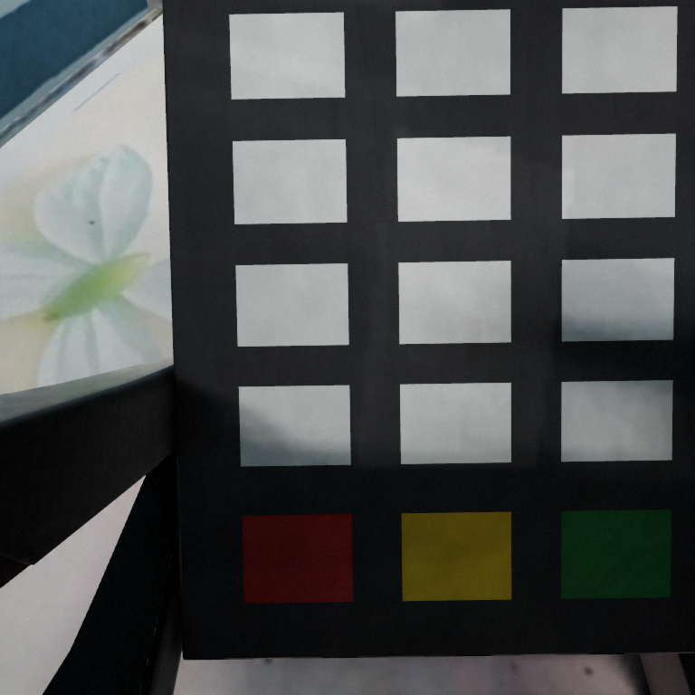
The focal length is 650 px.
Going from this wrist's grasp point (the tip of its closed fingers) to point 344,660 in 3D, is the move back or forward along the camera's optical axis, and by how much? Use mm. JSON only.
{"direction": "forward", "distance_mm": 25}

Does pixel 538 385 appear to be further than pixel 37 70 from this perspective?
No

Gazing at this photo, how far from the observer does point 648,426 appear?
0.212 ft

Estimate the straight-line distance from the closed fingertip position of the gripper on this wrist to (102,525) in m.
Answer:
0.077

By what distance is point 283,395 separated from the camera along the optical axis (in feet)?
0.212

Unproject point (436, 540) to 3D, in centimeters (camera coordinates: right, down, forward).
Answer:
(0.9, 1.9, 6.5)

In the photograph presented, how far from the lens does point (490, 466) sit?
0.065 meters

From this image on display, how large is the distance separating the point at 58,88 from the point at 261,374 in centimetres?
29.8

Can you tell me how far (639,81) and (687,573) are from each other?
0.160 ft

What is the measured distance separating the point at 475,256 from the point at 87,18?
0.331 m

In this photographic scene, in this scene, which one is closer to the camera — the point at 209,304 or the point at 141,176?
the point at 209,304

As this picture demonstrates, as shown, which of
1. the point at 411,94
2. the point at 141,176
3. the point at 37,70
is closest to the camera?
the point at 411,94

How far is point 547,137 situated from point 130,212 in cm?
15.2

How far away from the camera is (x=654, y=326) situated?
64 millimetres

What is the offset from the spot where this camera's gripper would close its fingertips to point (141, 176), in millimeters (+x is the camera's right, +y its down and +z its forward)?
(-74, -58, 115)

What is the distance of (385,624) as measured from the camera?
66 millimetres

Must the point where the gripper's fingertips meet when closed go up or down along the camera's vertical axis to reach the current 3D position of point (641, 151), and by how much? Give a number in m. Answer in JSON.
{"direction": "up", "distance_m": 0.025}

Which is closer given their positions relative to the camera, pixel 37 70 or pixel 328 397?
pixel 328 397

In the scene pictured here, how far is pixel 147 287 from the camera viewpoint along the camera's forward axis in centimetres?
16.9

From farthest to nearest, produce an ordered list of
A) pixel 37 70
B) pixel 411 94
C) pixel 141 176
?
1. pixel 37 70
2. pixel 141 176
3. pixel 411 94

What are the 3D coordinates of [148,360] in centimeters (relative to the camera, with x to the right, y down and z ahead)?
(-4.7, 0.3, 15.3)

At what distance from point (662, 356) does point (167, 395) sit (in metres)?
0.049

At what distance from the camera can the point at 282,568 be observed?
0.215 feet

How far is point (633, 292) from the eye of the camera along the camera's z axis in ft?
0.210

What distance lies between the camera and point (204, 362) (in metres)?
0.064

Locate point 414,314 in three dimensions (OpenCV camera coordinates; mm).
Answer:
(7, -3, 64)

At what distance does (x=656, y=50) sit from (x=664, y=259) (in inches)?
0.79
